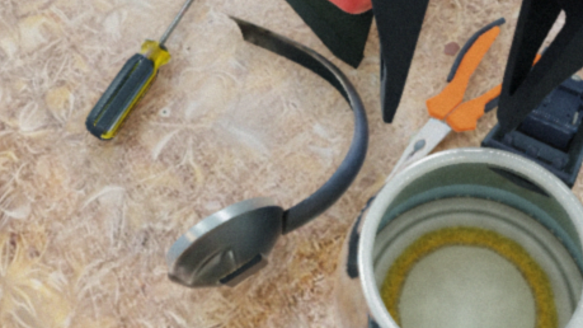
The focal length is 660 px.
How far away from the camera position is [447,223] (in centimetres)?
44.9

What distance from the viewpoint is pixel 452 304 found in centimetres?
42.9

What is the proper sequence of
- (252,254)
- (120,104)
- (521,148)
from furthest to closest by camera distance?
(120,104)
(252,254)
(521,148)

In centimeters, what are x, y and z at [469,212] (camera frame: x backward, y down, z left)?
(-44.5, 3.3, -11.9)

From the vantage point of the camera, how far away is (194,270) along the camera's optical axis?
1.449 ft

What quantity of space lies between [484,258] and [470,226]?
23mm

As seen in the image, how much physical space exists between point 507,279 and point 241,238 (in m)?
0.17

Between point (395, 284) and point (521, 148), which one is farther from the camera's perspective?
point (395, 284)

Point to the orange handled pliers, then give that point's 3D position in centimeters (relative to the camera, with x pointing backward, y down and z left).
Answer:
(429, 140), at (-50.9, -1.8, -10.6)

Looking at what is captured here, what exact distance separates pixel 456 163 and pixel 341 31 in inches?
10.96

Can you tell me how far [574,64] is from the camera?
0.24 metres

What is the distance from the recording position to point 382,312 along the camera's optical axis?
286 mm

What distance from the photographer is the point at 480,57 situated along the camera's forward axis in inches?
20.45

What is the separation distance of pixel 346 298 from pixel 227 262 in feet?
0.44

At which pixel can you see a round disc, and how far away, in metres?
[214,242], 0.432 metres

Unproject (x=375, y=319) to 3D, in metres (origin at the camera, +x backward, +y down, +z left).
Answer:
(-0.287, 0.067, -0.036)

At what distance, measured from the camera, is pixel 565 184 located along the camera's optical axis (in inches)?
11.50

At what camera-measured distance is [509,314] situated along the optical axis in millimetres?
419

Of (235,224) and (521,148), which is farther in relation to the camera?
(235,224)

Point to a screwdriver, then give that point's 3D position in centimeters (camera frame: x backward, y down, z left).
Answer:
(140, 82), at (-56.7, -7.0, 12.9)
